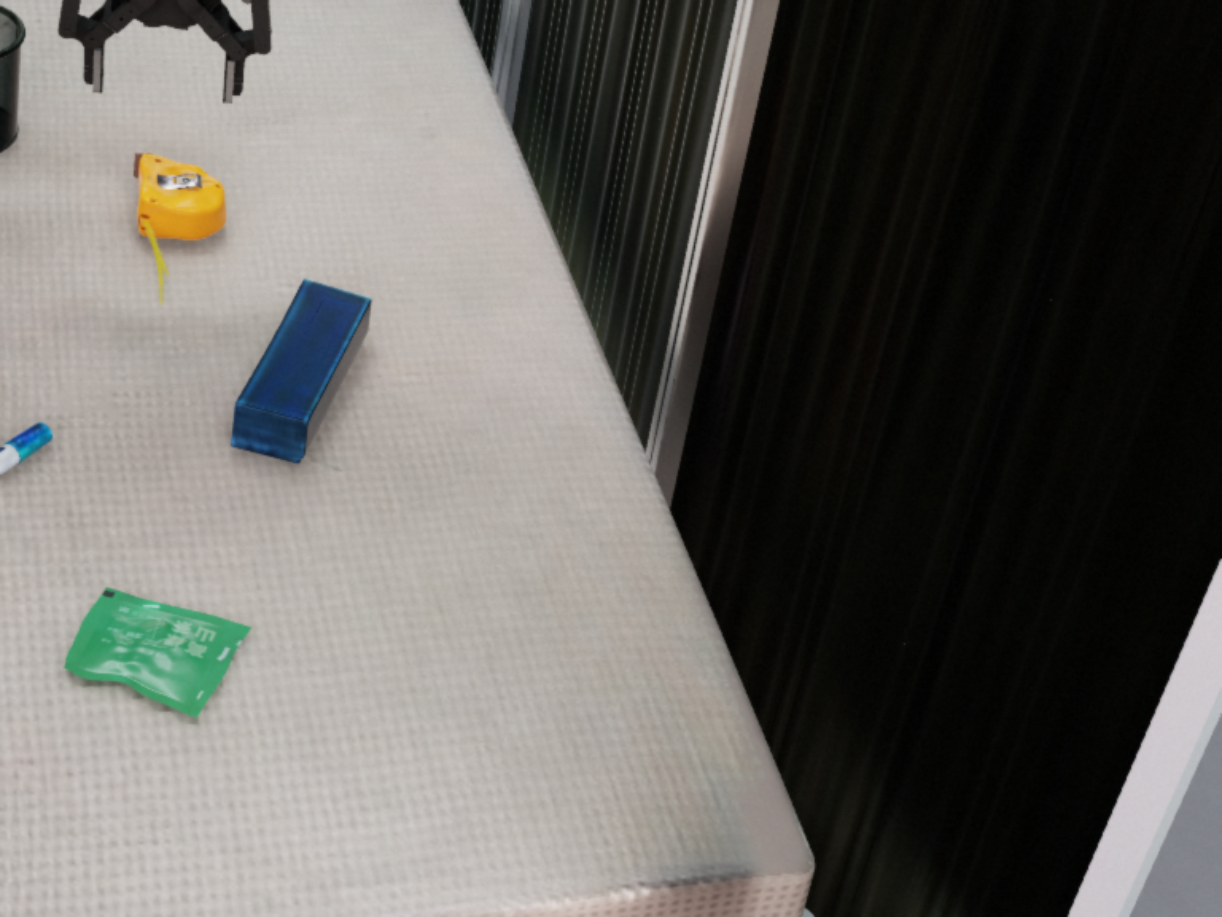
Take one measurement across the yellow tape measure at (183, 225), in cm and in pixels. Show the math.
Real size: about 6.7 cm
Endpoints: (138, 229), (225, 223)
Size in pixels = sqrt((225 - 138)^2 + (229 - 223)^2) = 87 px
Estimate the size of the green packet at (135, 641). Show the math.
Real size: about 9.8 cm
Endpoints: (82, 622), (225, 673)
Size in pixels = sqrt((225 - 82)^2 + (673 - 622)^2) = 152 px
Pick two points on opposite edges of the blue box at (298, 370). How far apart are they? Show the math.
Real size: about 5.8 cm
Endpoints: (264, 353), (337, 390)
Size in pixels = sqrt((337 - 264)^2 + (390 - 353)^2) = 82 px
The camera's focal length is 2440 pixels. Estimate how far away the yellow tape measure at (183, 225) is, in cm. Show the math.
Distance = focal length * real size / size in pixels = 2440 * 6.7 / 87 = 187.9 cm
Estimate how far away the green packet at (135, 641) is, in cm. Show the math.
Distance = focal length * real size / size in pixels = 2440 * 9.8 / 152 = 157.3 cm
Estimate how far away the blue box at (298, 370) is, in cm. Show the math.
Distance = focal length * real size / size in pixels = 2440 * 5.8 / 82 = 172.6 cm
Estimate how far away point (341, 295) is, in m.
1.786
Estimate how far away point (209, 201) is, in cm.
186.2
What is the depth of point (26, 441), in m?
1.651
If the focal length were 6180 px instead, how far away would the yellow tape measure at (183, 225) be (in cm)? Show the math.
Distance = focal length * real size / size in pixels = 6180 * 6.7 / 87 = 475.9 cm
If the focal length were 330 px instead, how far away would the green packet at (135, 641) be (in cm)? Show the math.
Distance = focal length * real size / size in pixels = 330 * 9.8 / 152 = 21.3 cm
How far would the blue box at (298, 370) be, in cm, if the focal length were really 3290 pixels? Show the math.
Distance = focal length * real size / size in pixels = 3290 * 5.8 / 82 = 232.7 cm
